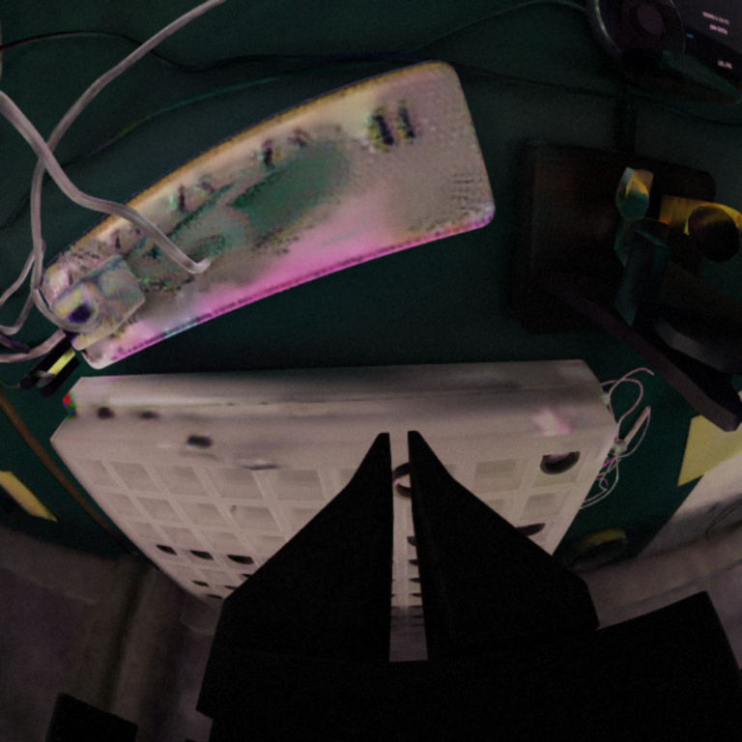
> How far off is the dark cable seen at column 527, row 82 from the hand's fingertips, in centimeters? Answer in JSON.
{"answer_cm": 16.0}
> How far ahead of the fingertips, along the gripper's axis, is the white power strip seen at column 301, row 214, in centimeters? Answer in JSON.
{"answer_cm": 6.3}
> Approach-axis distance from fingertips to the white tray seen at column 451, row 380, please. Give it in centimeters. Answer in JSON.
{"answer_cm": 8.6}
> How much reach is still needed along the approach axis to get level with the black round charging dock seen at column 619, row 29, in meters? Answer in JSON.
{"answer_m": 0.071}
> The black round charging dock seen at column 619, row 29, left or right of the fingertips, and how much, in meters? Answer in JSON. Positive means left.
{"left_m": -0.099}
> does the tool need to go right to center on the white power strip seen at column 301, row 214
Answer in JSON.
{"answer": false}
